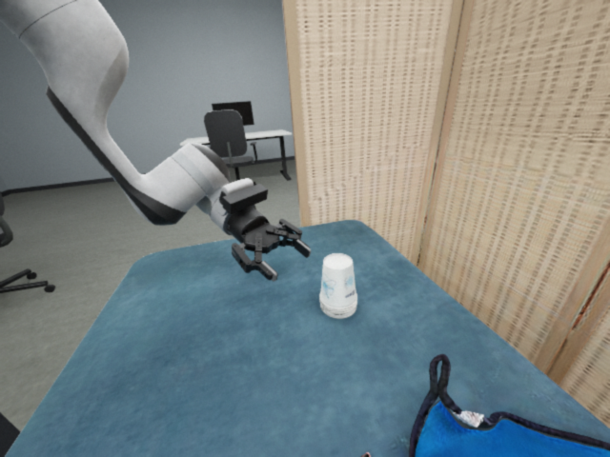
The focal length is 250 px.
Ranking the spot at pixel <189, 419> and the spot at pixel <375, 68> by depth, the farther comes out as the spot at pixel <375, 68>.
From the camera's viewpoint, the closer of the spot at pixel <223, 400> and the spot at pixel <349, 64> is the spot at pixel <223, 400>.
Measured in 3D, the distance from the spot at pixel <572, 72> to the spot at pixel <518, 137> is 5.8 in.
